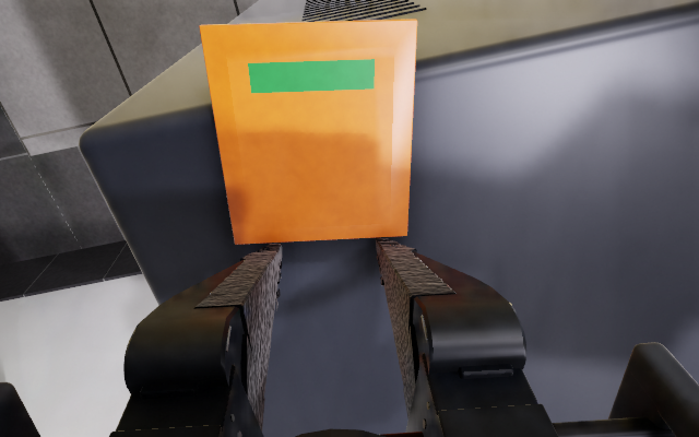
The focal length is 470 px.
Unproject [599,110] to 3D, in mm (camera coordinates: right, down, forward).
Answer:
(85, -37, 160)

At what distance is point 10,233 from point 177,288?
1367 mm

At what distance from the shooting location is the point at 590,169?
0.171 meters

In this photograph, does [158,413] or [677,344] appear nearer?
[158,413]

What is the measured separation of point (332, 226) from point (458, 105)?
6.0cm

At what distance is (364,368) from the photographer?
213 mm

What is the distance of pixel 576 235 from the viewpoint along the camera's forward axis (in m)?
0.185

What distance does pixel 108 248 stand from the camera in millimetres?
1268

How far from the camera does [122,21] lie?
3.374 feet

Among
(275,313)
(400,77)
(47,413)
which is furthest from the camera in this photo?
(47,413)

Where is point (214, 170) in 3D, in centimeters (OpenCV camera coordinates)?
(-4.7, -1.6, 16.2)

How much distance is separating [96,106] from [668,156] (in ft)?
3.969

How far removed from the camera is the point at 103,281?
1.138m

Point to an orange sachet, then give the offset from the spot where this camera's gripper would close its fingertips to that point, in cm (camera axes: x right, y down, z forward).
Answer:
(333, 113), offset (0.3, -4.2, -2.9)

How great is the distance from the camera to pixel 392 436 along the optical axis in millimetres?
96

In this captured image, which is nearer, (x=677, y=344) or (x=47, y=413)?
(x=677, y=344)

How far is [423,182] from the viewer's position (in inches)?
6.66

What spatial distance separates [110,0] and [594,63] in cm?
112.1
